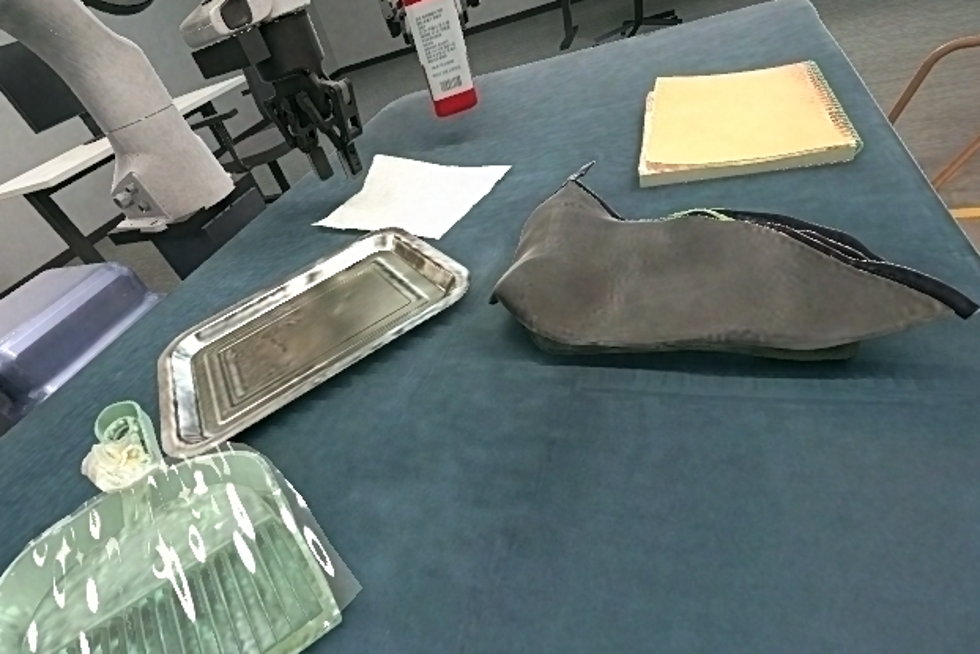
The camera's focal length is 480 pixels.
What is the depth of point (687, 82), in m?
0.52
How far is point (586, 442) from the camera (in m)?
0.25
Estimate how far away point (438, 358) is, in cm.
33.7
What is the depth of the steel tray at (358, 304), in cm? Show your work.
True size: about 26.0 cm
Edges: (161, 412), (434, 248)
Apparent size = sqrt((434 - 161)^2 + (412 - 248)^2) = 318 px
Distance = focal length * true size / apparent size = 480 * 26.0 / 318 = 39.2 cm
